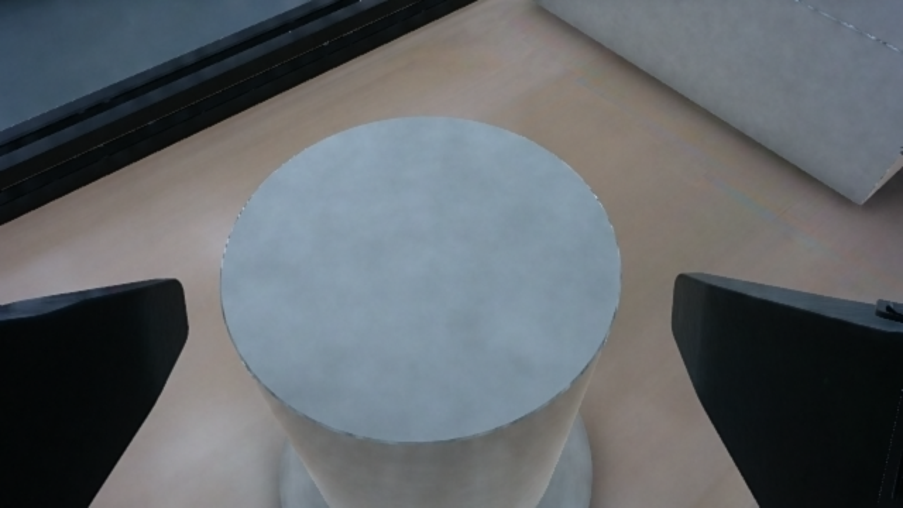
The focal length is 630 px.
1. How much further along its pointing direction must the tool tip go to reach the level of the spot at [629, 371]? Measure in mm.
62 millimeters
2. How far does the hand need to go straight ahead to be even with the spot at [610, 74]? Measure in mm.
167 millimeters
3. please estimate depth for the spot at [881, 178]
Measure in mm.
202 millimeters
